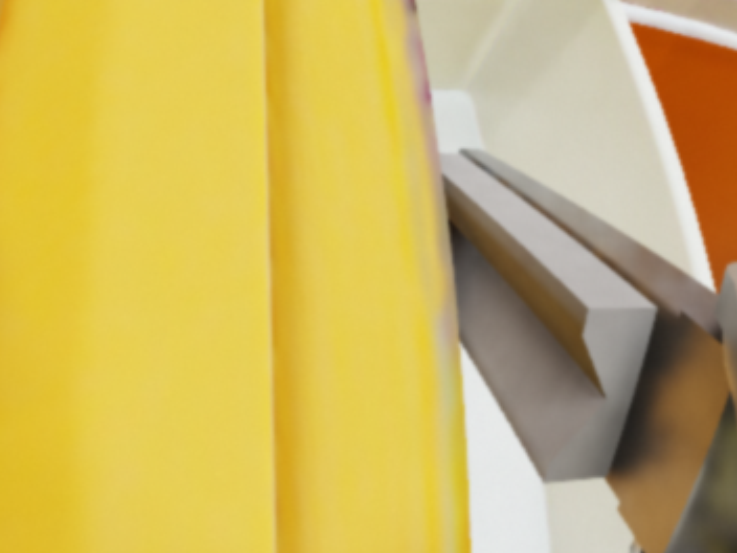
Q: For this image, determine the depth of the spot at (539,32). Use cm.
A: 31.0 cm
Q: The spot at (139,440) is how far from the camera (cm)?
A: 6.9 cm
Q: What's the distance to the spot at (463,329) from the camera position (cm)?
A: 9.1 cm
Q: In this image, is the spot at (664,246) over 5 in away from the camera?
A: yes
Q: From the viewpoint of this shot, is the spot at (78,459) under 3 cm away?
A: no
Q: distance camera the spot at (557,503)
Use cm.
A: 30.7 cm
